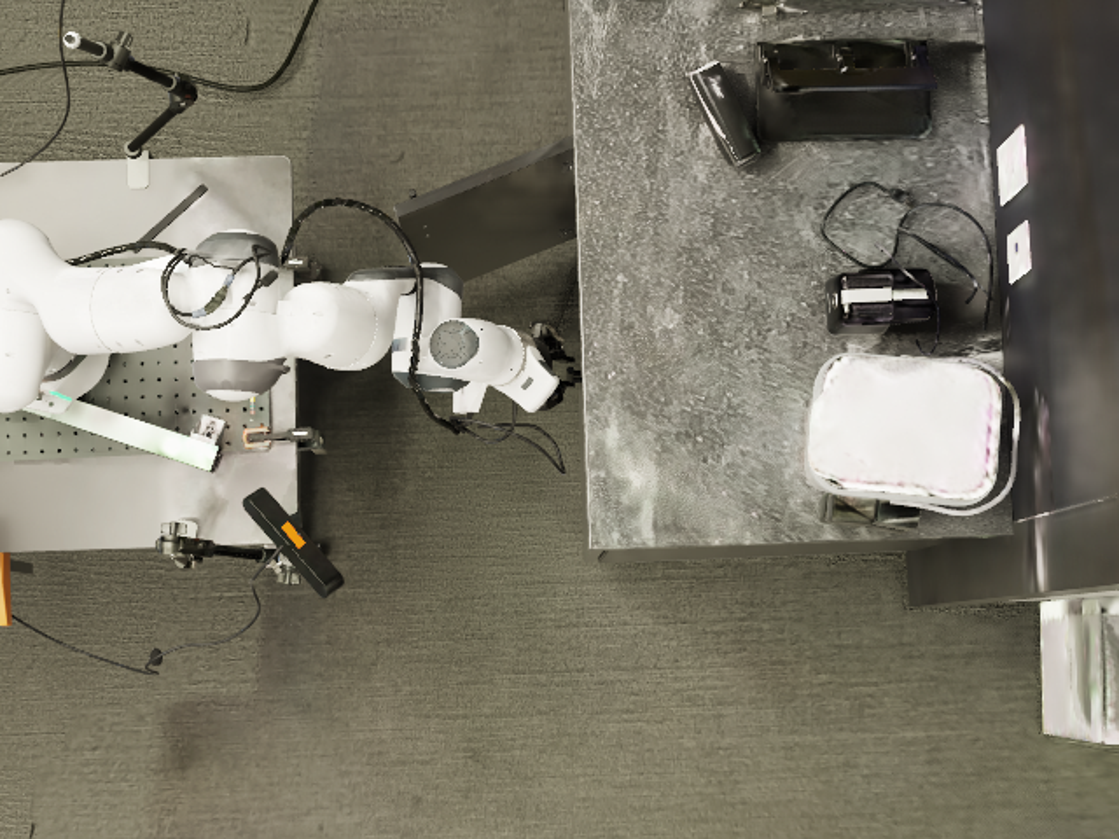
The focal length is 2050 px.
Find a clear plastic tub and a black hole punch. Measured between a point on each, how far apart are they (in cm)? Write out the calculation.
Clear plastic tub: pixel (894, 427), depth ≈ 276.3 cm
Black hole punch: pixel (873, 81), depth ≈ 294.9 cm
Offset across the image ≈ 49.6 cm
Depth offset = 294.9 - 276.3 = 18.6 cm
Straight-line distance = √(offset across the image² + depth offset²) = √(49.6² + 18.6²) = 53.0 cm
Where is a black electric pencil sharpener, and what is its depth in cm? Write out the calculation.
Location: (901, 298)
Edge pixels: (825, 304), (931, 298)
Span in the image = √((931 - 825)² + (304 - 298)²) = 106 px
Physical span ≈ 15.6 cm
Depth = focal length × physical span / span in the image = 2050 × 15.6 / 106 = 301.7 cm
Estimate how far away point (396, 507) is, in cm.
386.3
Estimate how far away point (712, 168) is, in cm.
306.1
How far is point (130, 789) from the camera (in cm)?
379.9
